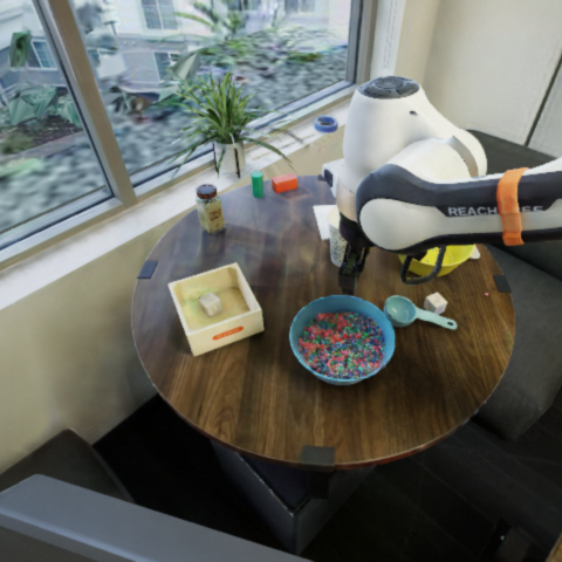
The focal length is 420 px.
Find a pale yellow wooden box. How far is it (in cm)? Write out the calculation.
Location: (234, 326)
Endpoints: (180, 320), (252, 294)
Size in pixels = √((252 - 180)² + (320 - 294)²) = 77 px
Real size ≈ 13.0 cm
Depth = focal length · real size / size in pixels = 420 · 13.0 / 77 = 70.9 cm
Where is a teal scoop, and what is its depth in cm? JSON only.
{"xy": [405, 315], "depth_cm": 81.7}
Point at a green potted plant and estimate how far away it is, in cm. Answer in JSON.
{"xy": [233, 162], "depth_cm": 143.2}
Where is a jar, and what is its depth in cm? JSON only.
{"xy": [211, 225], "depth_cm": 94.5}
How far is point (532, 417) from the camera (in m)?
1.521
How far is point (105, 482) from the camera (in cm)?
120.2
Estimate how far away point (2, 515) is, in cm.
18.8
